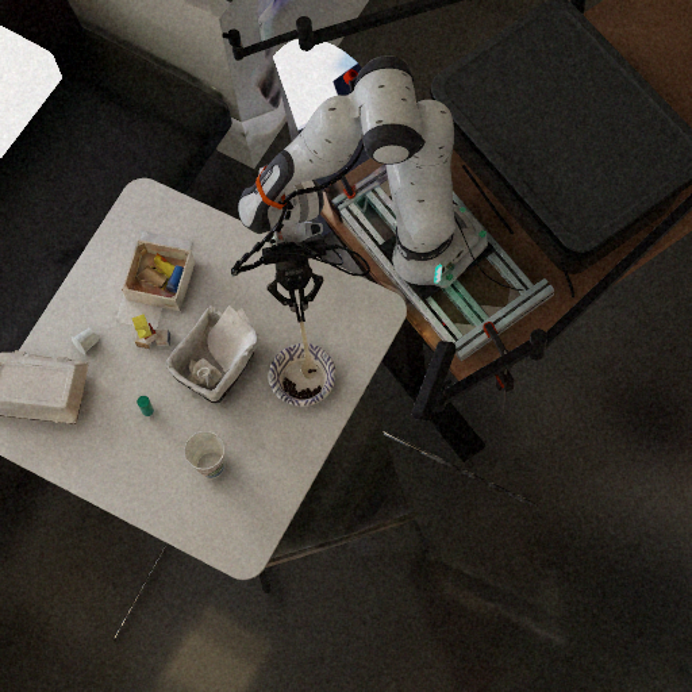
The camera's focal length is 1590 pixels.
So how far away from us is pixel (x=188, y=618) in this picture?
4.18 m
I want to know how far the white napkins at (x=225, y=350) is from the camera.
3.62 m
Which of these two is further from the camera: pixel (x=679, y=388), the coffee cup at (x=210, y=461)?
pixel (x=679, y=388)
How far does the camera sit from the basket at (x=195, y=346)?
3.64 m
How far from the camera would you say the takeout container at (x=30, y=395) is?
3.57 m
